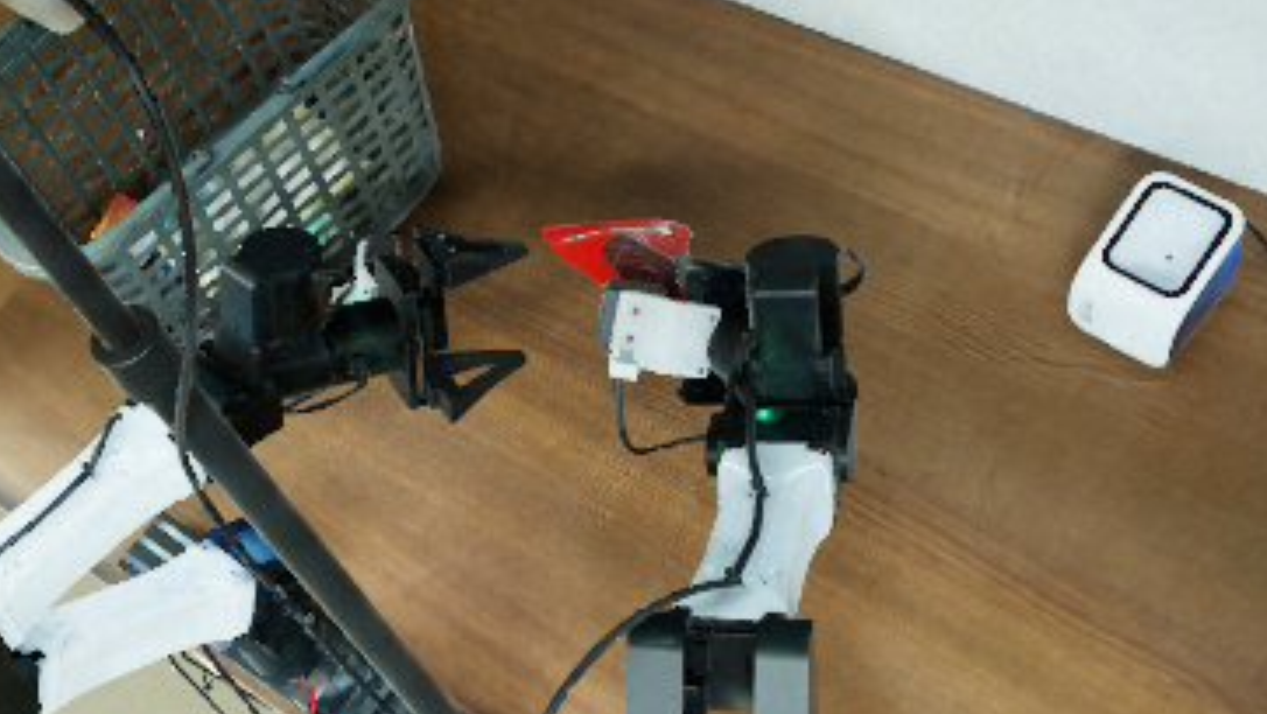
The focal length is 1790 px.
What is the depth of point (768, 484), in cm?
101.2
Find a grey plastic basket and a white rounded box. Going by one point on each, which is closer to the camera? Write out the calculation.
Grey plastic basket: at (390, 176), depth ≈ 172.4 cm
White rounded box: at (1146, 288), depth ≈ 138.6 cm
Comparison: 138.6 < 172.4
Closer to the camera: white rounded box
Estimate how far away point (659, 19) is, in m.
1.768
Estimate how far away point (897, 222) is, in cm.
156.1
